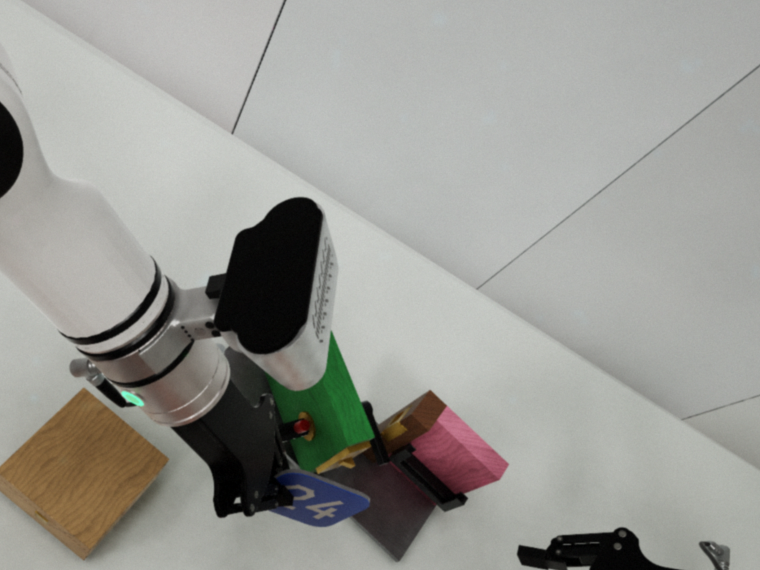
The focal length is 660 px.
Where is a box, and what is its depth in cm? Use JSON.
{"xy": [88, 476], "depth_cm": 55.7}
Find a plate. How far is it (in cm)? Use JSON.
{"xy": [312, 496], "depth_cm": 48.1}
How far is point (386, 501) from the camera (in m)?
0.72
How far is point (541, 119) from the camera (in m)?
0.68
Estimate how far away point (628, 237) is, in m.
0.75
